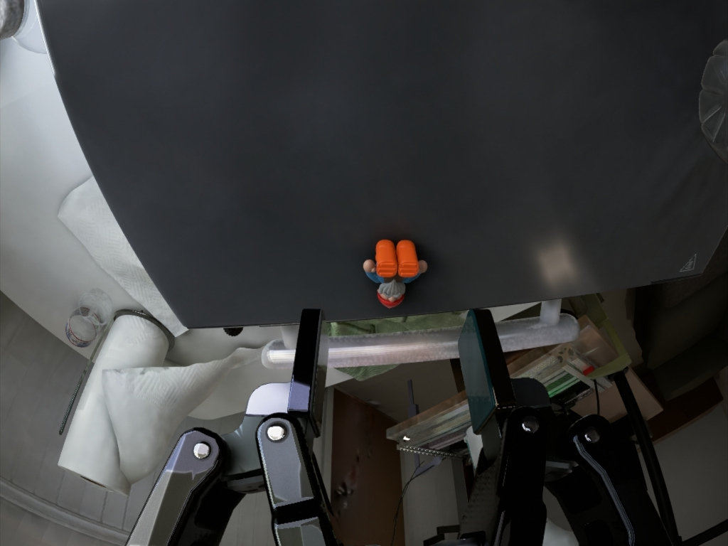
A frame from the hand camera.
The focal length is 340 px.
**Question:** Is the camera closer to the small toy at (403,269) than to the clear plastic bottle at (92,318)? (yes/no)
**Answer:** Yes.

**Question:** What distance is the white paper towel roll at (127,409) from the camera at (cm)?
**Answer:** ~35.1 cm.

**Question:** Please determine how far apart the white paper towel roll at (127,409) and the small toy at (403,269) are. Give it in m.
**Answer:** ~0.446 m.

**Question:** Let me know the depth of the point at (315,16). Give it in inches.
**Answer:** ~3.0 in.

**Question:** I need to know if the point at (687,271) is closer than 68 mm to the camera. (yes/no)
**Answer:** No.

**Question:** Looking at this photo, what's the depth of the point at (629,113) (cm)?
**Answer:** ~9.0 cm.

